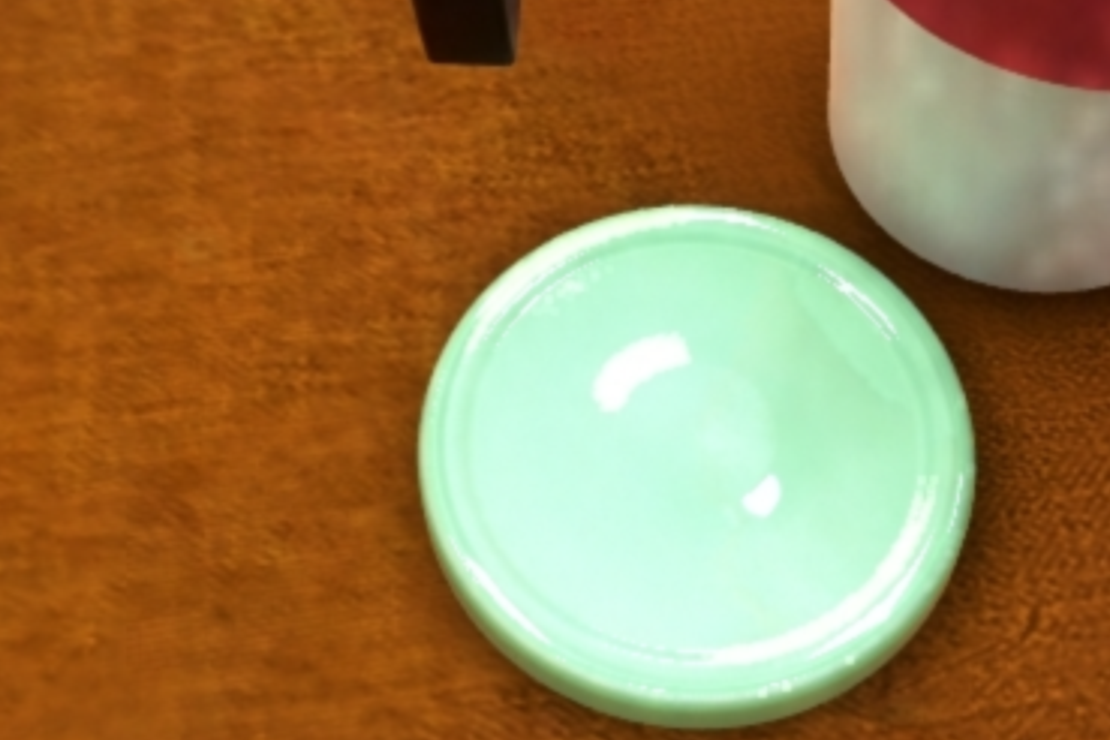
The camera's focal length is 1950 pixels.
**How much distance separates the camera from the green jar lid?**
Roughly 28.7 cm.

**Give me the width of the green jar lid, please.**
Roughly 8.4 cm.

